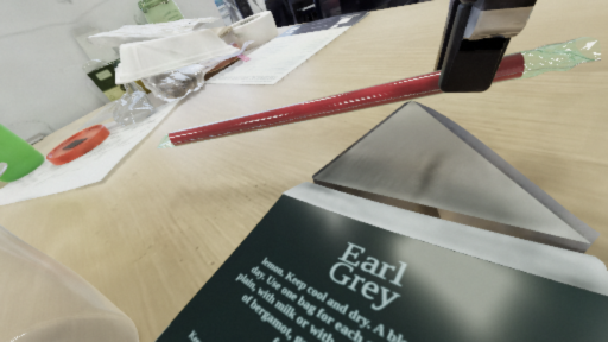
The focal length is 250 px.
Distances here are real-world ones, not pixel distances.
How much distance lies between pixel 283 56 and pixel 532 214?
0.45 metres

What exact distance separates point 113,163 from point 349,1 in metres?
1.42

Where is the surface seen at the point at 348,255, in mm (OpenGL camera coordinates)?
(10, -20, -57)

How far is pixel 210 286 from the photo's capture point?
0.203ft

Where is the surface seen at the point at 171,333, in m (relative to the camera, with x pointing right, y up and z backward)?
(-0.030, -0.037, -0.056)

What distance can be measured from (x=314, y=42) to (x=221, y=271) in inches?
17.95

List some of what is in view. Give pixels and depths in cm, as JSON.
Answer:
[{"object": "printed sheet", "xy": [315, 36], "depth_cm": 46.9}, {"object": "red stick", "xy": [361, 99], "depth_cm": 13.7}, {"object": "white paper sheet", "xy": [38, 185], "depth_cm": 35.0}, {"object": "red disc", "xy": [83, 140], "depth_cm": 40.3}, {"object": "white tray", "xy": [141, 65], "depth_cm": 42.8}, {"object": "clear plastic packaging", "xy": [124, 109], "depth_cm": 43.1}]

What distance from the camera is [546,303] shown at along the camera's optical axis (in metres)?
0.04

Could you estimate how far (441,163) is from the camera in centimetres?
7.0

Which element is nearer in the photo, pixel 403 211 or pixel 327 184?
pixel 403 211

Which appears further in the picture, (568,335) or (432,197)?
(432,197)

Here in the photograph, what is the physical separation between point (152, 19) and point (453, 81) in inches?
30.89

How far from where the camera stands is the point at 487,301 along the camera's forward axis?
4.2cm

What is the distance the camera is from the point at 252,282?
59mm

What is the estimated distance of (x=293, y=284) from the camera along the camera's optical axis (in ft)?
0.18

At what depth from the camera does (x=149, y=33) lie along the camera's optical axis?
0.48 meters

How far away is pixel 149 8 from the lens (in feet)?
2.06

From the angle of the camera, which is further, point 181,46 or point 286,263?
point 181,46
